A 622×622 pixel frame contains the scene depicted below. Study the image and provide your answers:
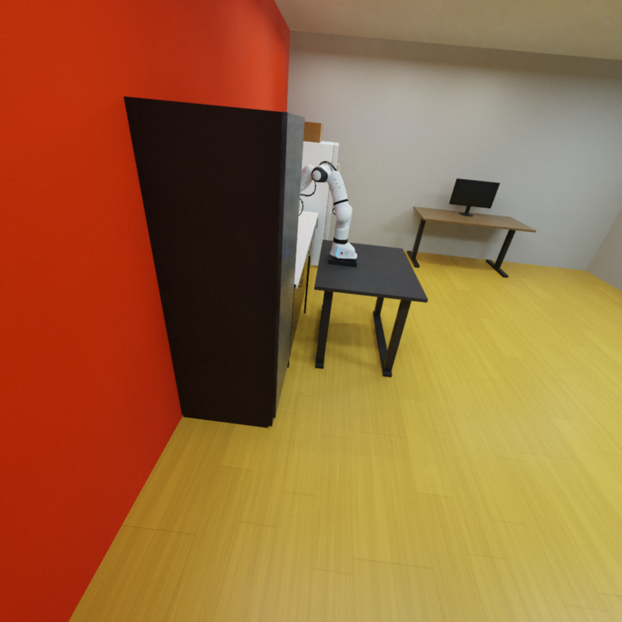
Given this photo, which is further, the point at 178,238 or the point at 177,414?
the point at 177,414

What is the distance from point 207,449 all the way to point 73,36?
1.859 m

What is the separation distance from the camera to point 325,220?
399.3cm

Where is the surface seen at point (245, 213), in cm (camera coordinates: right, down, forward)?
(-27.5, -41.1, 131.5)

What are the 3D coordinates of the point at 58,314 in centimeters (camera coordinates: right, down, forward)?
(-78.4, 1.2, 96.7)

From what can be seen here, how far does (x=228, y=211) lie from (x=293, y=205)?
1.257ft

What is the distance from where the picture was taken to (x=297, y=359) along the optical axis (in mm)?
2593

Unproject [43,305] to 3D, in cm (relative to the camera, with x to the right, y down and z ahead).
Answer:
(-78.2, -1.7, 91.2)

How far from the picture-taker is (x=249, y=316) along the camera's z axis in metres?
1.574

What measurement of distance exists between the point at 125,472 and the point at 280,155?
155.0cm

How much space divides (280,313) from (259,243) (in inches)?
14.84

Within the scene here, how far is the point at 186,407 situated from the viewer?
1964 millimetres

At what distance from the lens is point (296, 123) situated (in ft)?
4.489

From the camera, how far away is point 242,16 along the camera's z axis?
7.325ft

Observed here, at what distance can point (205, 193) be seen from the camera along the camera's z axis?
50.69 inches

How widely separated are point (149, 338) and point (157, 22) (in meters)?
1.346

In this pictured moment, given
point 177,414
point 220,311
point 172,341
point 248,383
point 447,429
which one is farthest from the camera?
point 447,429

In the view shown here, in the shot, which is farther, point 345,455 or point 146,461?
point 345,455

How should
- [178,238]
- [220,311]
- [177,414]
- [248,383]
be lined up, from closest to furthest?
[178,238]
[220,311]
[248,383]
[177,414]

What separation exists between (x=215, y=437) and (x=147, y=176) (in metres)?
1.465

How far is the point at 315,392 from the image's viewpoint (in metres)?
2.293

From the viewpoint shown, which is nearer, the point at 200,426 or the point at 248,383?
the point at 248,383

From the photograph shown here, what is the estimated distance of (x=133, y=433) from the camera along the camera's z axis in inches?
57.93
